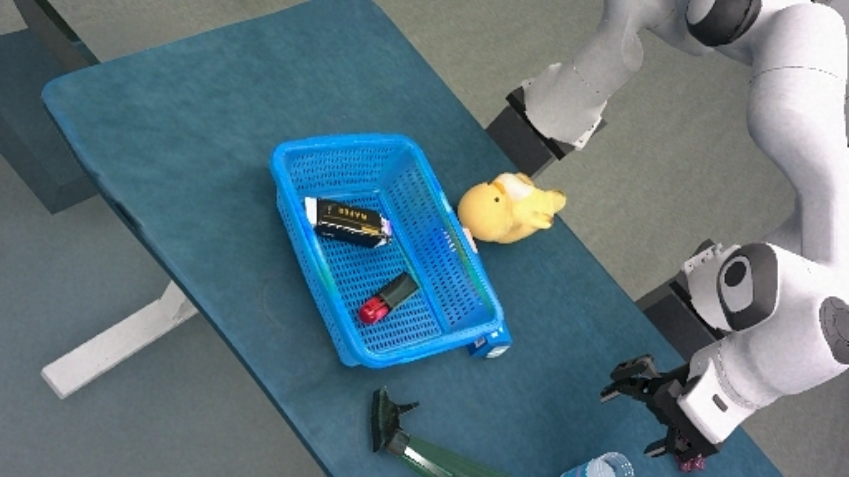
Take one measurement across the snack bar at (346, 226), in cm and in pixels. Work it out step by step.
Actual span ~ 5.5 cm
Edges: (343, 241), (351, 205)
Apparent span = sqrt((351 - 343)**2 + (241 - 205)**2) = 37 px
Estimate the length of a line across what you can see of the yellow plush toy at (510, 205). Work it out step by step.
Actual span ~ 11.6 cm
Edges: (499, 175), (523, 237)
Apparent span = sqrt((523 - 499)**2 + (237 - 175)**2) = 66 px
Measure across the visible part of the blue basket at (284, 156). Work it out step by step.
Actual span ~ 34.8 cm
Edges: (334, 135), (430, 354)
Apparent span = sqrt((430 - 334)**2 + (354 - 135)**2) = 239 px
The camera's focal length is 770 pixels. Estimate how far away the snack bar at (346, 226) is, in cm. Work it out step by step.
Depth = focal length * actual span / apparent span = 770 * 5.5 / 37 = 114.5 cm
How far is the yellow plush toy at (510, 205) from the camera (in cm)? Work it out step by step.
Depth = focal length * actual span / apparent span = 770 * 11.6 / 66 = 135.3 cm
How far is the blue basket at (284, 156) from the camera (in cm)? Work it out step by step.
Depth = focal length * actual span / apparent span = 770 * 34.8 / 239 = 112.1 cm
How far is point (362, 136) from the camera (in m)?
1.157
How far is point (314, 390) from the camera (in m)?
1.019
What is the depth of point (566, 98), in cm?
150.9
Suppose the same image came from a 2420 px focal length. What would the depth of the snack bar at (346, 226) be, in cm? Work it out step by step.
Depth = focal length * actual span / apparent span = 2420 * 5.5 / 37 = 359.7 cm
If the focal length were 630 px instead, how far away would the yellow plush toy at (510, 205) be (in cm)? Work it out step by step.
Depth = focal length * actual span / apparent span = 630 * 11.6 / 66 = 110.7 cm
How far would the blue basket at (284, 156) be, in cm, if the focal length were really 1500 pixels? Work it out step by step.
Depth = focal length * actual span / apparent span = 1500 * 34.8 / 239 = 218.4 cm
